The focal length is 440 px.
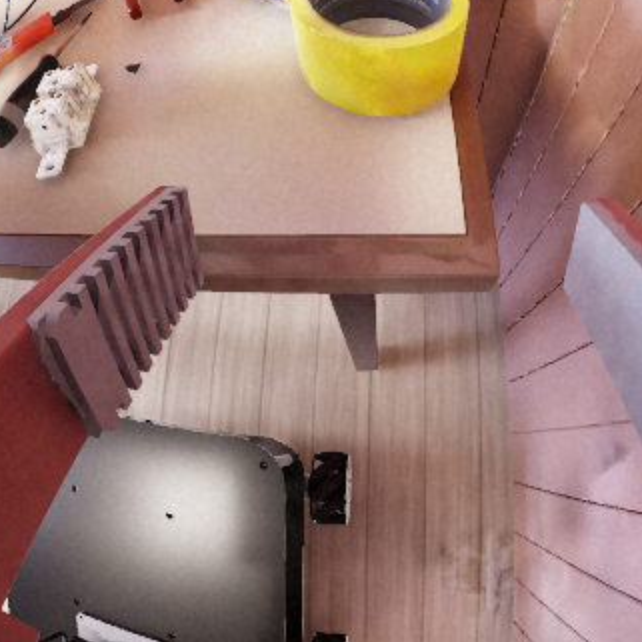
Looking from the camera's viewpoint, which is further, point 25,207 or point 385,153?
point 25,207

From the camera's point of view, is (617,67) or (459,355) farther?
(459,355)

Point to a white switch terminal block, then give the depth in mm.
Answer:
(55, 105), 216 mm

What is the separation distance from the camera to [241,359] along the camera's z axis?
1.017m

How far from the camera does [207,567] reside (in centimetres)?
61.6

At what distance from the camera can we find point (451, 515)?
2.864 feet

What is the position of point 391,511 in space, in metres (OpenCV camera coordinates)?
(0.134, 0.412, 0.893)

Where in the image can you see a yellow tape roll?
(413, 1)

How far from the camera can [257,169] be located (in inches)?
8.62

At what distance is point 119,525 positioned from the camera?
64.6 centimetres

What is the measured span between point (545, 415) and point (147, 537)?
0.688m

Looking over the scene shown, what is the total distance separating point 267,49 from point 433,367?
2.678 feet

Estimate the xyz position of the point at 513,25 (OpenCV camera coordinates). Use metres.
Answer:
(0.287, -0.445, 0.521)

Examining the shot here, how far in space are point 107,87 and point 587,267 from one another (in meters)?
0.309

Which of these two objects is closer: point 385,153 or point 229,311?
point 385,153

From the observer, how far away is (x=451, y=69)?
0.649ft

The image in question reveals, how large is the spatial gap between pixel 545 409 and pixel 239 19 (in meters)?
0.723

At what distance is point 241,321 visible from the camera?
1.040 metres

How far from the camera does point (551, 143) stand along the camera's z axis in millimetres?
603
